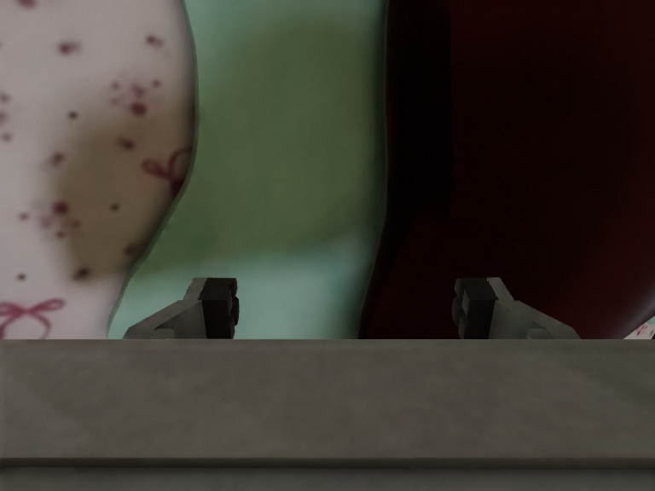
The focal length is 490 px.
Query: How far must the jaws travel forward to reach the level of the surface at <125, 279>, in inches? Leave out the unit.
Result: 0.8
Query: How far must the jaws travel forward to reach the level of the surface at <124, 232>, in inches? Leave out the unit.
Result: 0.9
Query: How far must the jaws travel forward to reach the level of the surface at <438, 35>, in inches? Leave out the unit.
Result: 1.1
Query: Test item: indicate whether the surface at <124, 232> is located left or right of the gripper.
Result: left
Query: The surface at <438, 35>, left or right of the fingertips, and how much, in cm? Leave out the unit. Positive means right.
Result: +3.1
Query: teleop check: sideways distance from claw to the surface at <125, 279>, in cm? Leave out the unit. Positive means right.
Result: -8.9
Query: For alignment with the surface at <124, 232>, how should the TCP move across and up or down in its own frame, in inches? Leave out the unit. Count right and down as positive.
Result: (-3.4, -0.5)
